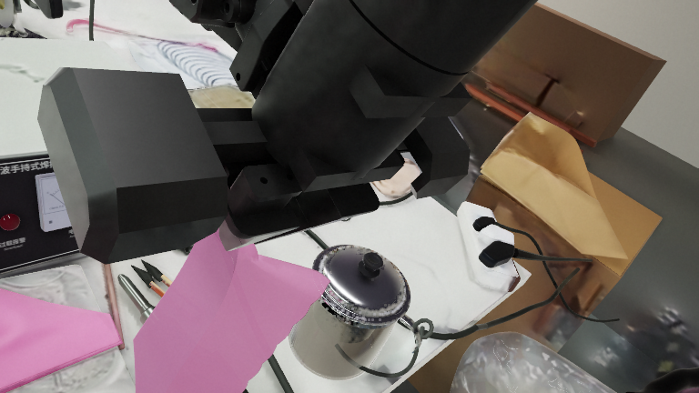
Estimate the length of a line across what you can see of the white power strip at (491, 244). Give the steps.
True span ≈ 8.0 cm
Edges: (468, 252), (514, 238)
Span in pixels = sqrt((514 - 468)^2 + (252 - 238)^2) = 48 px
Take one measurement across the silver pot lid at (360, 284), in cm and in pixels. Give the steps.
True span ≈ 10.6 cm
Edges: (314, 261), (408, 308)
Span in pixels = sqrt((408 - 314)^2 + (308 - 261)^2) = 105 px
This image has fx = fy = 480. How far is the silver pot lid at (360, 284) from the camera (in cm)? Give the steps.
Distance from the camera = focal length * true span / span in pixels = 480 * 10.6 / 105 = 48.5 cm
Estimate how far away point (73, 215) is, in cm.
14.0
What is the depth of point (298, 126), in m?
0.167
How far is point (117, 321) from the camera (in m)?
0.460
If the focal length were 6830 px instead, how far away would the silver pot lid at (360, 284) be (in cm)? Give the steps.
Distance from the camera = focal length * true span / span in pixels = 6830 * 10.6 / 105 = 689.5 cm
